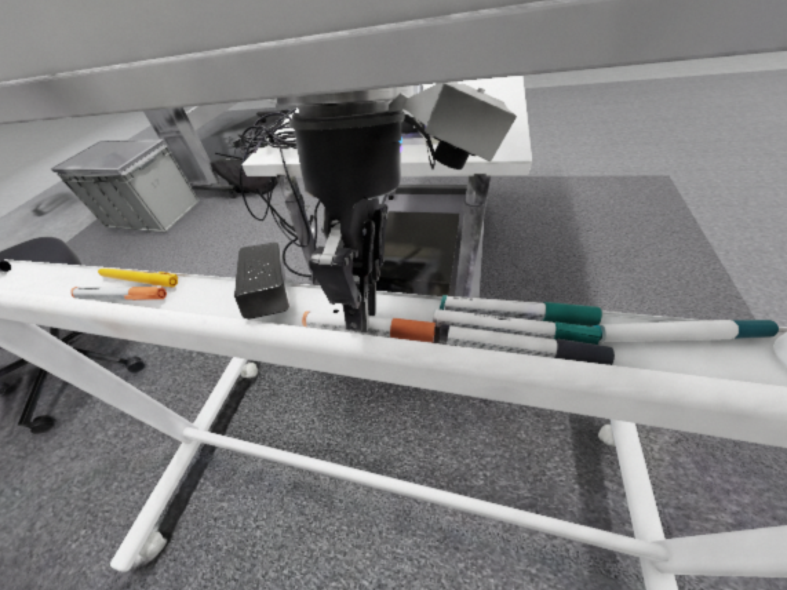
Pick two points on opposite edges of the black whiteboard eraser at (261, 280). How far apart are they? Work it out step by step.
Actual size ≈ 5.1 cm
Endpoints: (235, 284), (285, 277)
Size in pixels = √((285 - 235)² + (284 - 277)²) = 50 px
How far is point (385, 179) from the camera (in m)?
0.20
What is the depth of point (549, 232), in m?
1.54
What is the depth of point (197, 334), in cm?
32.9
